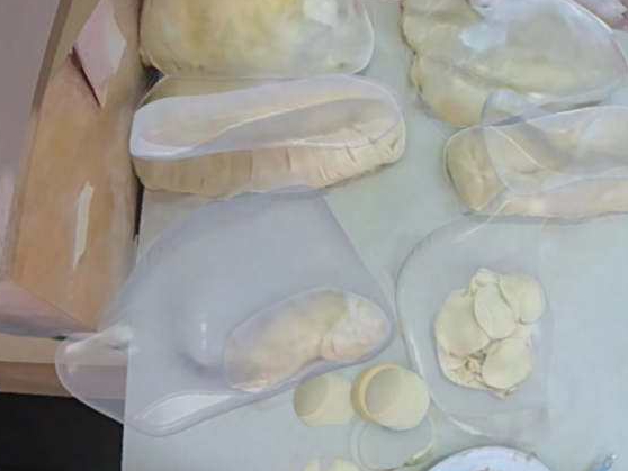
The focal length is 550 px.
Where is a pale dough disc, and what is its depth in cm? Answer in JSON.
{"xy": [316, 397], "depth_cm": 60.8}
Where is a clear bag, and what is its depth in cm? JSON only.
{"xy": [256, 316], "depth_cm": 52.4}
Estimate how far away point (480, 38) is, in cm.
61.7
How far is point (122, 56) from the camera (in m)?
0.59
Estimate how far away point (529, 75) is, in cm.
62.3
